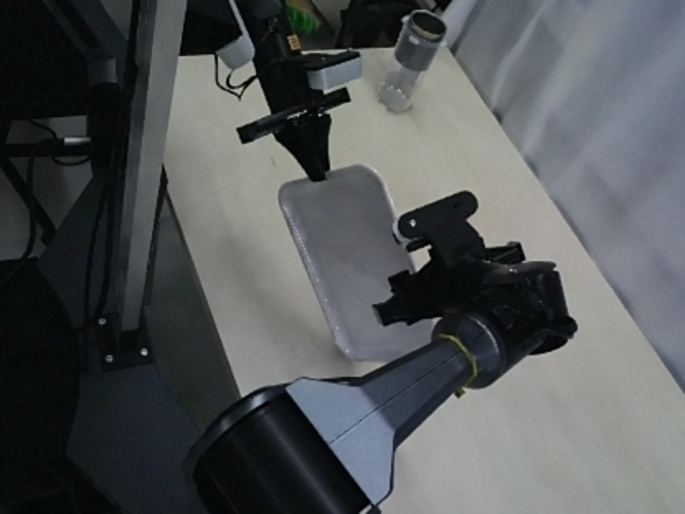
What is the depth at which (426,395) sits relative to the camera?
401 millimetres

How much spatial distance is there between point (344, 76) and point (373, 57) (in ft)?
2.203

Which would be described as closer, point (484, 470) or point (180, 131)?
point (484, 470)

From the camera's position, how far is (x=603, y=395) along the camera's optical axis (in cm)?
102.8

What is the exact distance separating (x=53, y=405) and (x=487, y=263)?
1.714ft

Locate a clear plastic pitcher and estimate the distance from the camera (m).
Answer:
[403, 78], 1.213 m

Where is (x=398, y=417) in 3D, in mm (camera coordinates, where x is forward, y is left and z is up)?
(381, -32, -91)

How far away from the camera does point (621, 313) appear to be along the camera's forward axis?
1142mm

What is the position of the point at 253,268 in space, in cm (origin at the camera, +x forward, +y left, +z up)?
(97.8, 13.0, -1.7)

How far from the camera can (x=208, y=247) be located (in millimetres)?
977

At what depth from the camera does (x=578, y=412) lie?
0.997 m

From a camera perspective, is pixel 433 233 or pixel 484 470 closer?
pixel 433 233

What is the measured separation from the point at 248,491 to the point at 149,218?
32.4cm

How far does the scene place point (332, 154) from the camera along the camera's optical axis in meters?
1.160

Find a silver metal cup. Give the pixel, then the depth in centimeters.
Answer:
[434, 30], 119.5 centimeters

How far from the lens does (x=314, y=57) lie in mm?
729

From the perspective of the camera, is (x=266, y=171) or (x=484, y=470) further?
(x=266, y=171)

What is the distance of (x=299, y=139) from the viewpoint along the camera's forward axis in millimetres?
780

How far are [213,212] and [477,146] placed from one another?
0.552 metres
